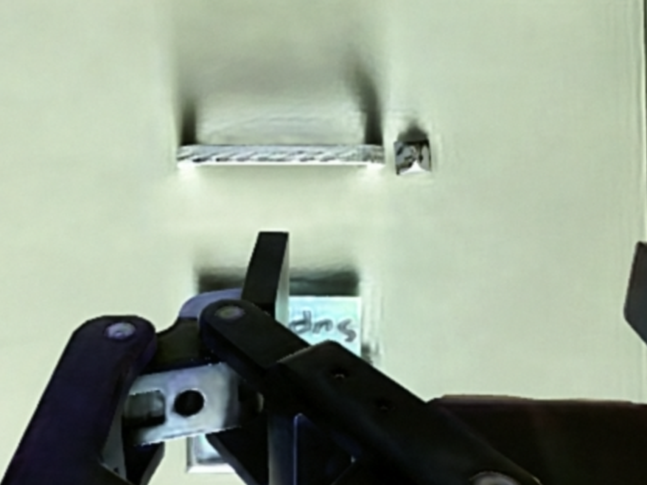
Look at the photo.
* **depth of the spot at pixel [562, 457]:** 0.09m
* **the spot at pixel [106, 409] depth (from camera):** 0.09m
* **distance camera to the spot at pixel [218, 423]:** 0.12m
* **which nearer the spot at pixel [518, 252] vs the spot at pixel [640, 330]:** the spot at pixel [640, 330]
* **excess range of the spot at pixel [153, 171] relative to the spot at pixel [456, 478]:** 0.22m
